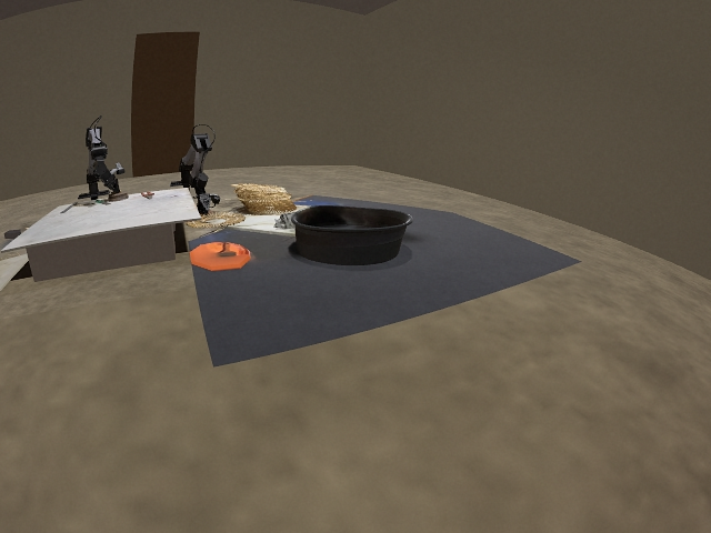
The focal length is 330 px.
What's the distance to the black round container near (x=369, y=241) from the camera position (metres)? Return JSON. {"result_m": 1.15}
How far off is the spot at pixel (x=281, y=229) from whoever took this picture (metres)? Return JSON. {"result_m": 1.52}
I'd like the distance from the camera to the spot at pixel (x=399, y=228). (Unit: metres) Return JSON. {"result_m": 1.16}
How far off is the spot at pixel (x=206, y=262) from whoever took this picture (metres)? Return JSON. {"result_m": 1.08}
